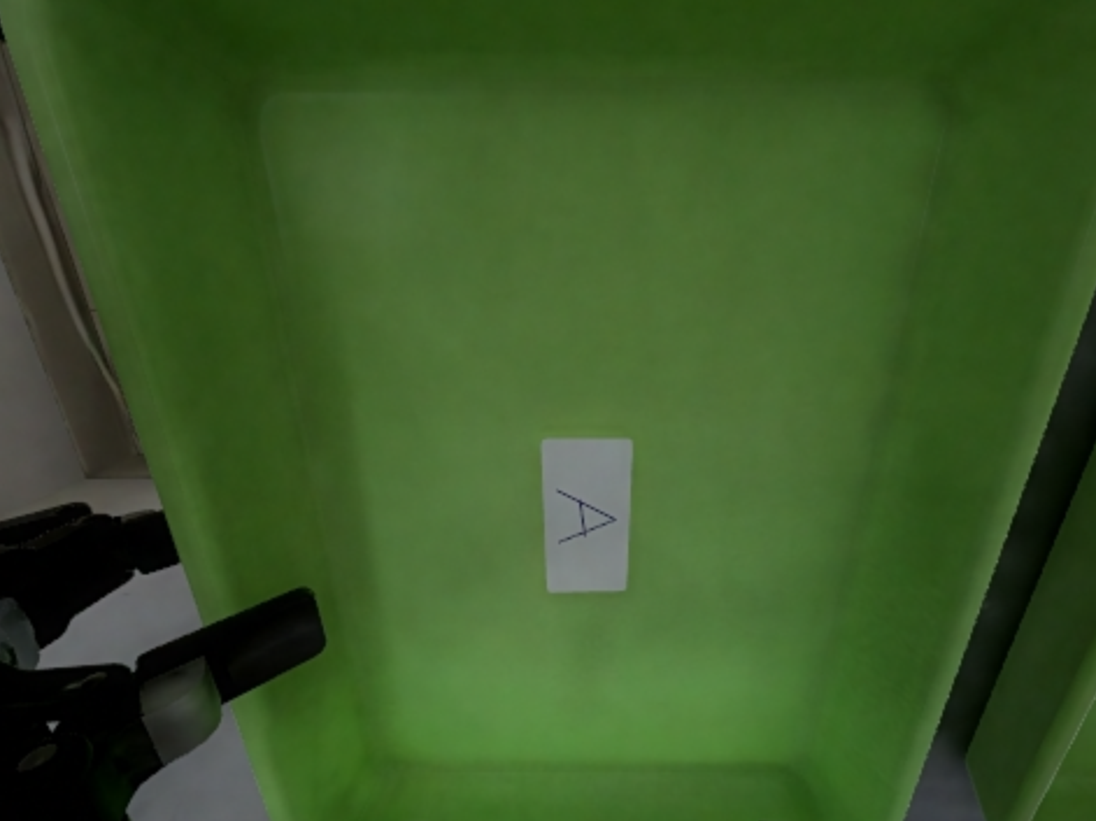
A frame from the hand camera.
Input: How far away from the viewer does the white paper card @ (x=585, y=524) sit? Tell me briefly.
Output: 19.9 cm or so.
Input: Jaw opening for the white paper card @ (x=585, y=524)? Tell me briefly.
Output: 3.7 cm, roughly.
